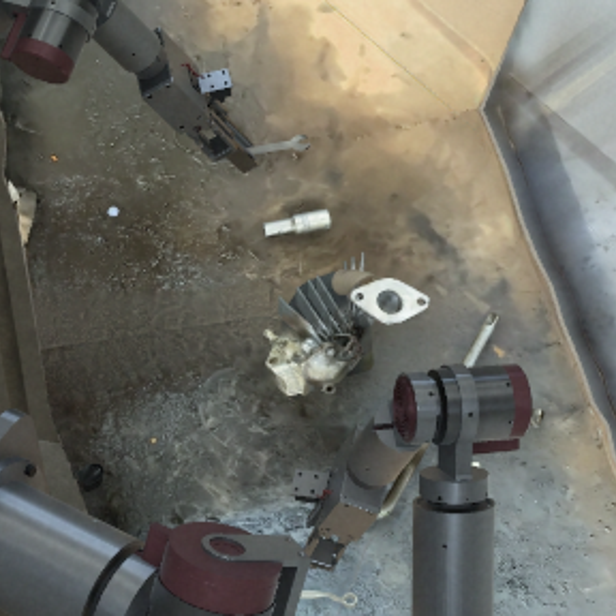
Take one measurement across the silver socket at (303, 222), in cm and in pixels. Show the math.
Physical size ≈ 7.6 cm
Endpoints: (263, 231), (329, 218)
Size in pixels = √((329 − 263)² + (231 − 218)²) = 67 px
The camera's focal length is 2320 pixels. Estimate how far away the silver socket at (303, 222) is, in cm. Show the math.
Distance = focal length × physical size ÷ size in pixels = 2320 × 7.6 ÷ 67 = 263.2 cm
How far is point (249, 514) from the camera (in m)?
2.430
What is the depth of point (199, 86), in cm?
254.0
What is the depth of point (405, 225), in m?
2.659
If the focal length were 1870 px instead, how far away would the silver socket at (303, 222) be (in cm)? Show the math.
Distance = focal length × physical size ÷ size in pixels = 1870 × 7.6 ÷ 67 = 212.1 cm
